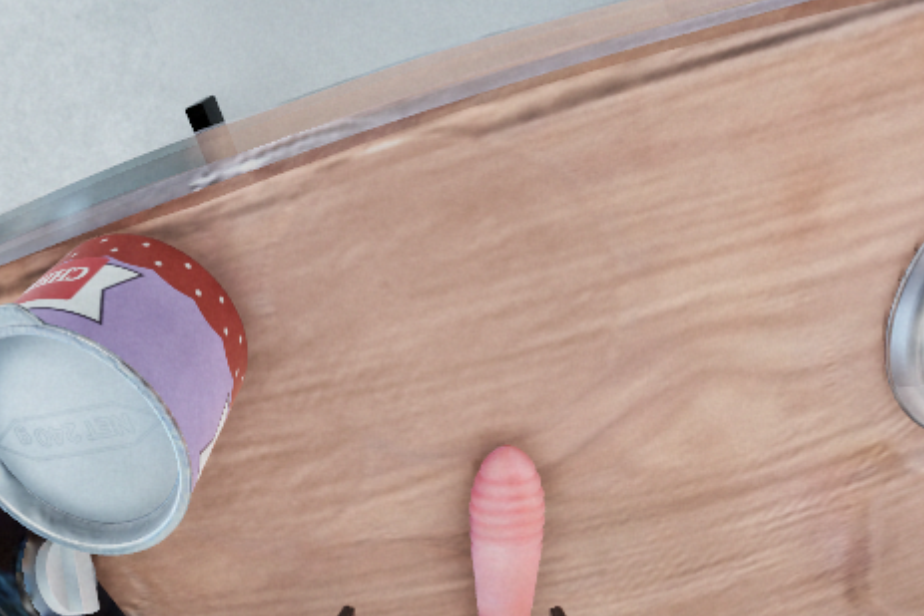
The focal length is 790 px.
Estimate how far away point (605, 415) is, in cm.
22.5
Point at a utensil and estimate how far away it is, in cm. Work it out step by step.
Pixel: (503, 593)
Edge pixels: (474, 580), (536, 581)
Size in the image = √((536 - 474)² + (581 - 580)²) = 62 px
Physical size ≈ 2.0 cm
Distance from the camera = focal length · physical size / size in the image = 790 · 2.0 / 62 = 25.5 cm
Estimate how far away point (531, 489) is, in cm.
22.3
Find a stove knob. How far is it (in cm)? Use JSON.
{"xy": [70, 569], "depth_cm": 23.1}
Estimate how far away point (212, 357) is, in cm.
18.8
